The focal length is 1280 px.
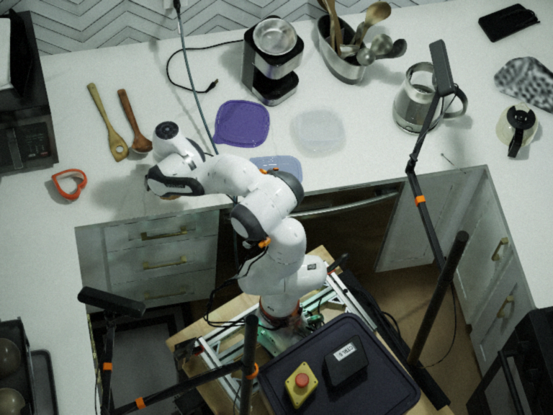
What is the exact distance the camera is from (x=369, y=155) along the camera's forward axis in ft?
13.418

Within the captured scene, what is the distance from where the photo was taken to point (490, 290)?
4424mm

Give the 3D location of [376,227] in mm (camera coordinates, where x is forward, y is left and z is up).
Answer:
(4416, -347, -68)

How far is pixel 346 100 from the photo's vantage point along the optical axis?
417.6 centimetres

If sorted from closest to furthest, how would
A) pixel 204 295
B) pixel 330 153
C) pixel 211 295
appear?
pixel 211 295 → pixel 330 153 → pixel 204 295

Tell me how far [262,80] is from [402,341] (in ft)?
3.115

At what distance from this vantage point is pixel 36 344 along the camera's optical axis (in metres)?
3.732

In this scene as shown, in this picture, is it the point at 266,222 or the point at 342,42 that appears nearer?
the point at 266,222

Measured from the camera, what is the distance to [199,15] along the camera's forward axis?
163.47 inches

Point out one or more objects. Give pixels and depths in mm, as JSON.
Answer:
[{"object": "wooden spoon", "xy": [381, 9], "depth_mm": 4007}, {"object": "brown wooden ladle", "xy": [145, 144], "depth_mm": 4042}, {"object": "drawer", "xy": [163, 253], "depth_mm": 4240}, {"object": "emergency stop box", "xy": [302, 377], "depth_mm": 3638}]

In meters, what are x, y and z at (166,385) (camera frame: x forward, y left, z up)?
(4.647, 0.400, -0.650)

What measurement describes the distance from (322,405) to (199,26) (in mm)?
1334

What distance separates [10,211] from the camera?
391.7 cm

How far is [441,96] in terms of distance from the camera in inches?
138.73

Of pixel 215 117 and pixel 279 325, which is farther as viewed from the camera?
pixel 215 117

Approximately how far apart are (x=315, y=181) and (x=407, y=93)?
39.8cm

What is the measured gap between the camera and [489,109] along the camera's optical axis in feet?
13.771

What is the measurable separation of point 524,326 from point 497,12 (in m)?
1.116
